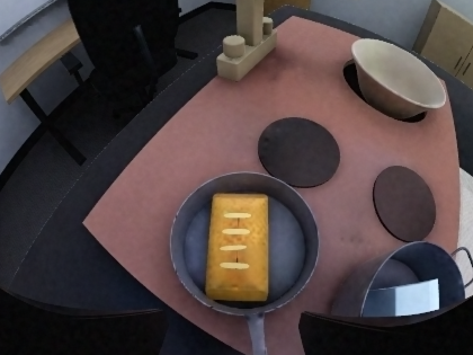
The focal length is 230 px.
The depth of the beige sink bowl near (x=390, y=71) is 353 millimetres.
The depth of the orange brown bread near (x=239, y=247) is 163 millimetres.
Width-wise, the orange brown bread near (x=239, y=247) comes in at 47 millimetres.
